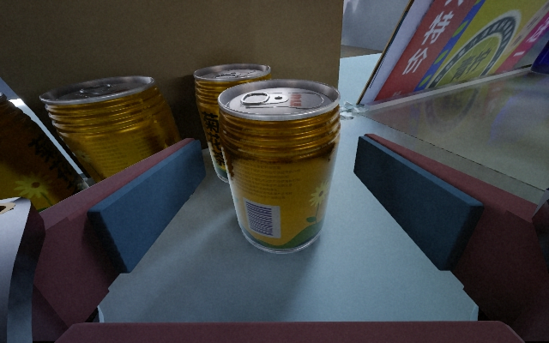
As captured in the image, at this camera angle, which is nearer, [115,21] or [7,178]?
[7,178]

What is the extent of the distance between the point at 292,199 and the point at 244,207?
0.099 ft

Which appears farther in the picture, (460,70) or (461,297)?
(460,70)

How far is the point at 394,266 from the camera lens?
0.380 ft

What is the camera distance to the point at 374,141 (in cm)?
8.3

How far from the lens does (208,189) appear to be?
17.7 cm

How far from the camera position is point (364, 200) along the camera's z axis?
15.9 cm

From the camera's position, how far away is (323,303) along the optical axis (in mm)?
102

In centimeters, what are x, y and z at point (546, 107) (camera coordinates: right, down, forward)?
(41.8, -9.8, 29.8)

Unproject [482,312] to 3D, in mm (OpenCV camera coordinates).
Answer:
(44, 30, 41)

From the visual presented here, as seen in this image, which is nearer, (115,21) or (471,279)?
(471,279)

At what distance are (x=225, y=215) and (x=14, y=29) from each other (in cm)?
18.7

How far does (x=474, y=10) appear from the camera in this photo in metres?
0.299

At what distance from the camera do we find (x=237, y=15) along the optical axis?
0.580 ft

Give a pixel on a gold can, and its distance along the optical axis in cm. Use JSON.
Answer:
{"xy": [283, 154], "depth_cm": 7.8}

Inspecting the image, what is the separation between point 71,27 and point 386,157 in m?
0.221

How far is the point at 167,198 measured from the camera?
6.7 centimetres

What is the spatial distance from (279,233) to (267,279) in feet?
0.094
